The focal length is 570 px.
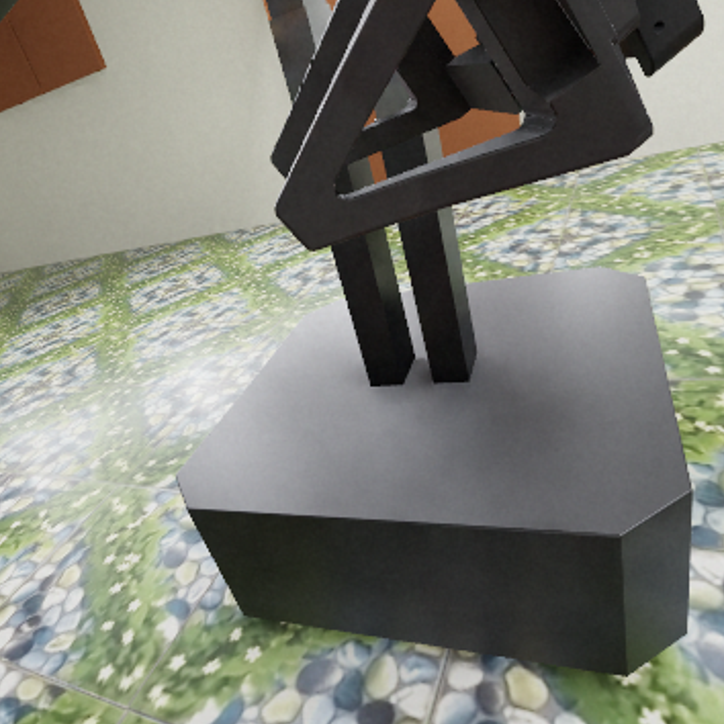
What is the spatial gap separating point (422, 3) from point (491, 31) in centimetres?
1.7

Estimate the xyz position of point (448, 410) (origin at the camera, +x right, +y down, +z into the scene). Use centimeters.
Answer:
(10.6, 7.3, 73.8)

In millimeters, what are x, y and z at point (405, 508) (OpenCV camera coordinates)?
(42, 164, 600)

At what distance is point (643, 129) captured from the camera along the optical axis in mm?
124

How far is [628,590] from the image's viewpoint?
0.546 metres

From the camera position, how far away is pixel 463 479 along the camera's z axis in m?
0.618

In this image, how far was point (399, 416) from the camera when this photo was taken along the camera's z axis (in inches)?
29.64

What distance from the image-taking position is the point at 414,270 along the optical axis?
2.376ft

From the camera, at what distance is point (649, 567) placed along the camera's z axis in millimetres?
548

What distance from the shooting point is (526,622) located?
1.987 feet

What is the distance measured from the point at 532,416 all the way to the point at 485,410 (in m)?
0.058

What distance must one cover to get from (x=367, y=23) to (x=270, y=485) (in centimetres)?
62.6

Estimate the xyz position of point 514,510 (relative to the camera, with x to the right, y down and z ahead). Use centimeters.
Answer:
(14.5, 15.4, 56.3)

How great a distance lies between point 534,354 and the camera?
0.805 metres

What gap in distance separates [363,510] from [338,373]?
32.2cm

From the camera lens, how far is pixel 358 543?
0.620 m
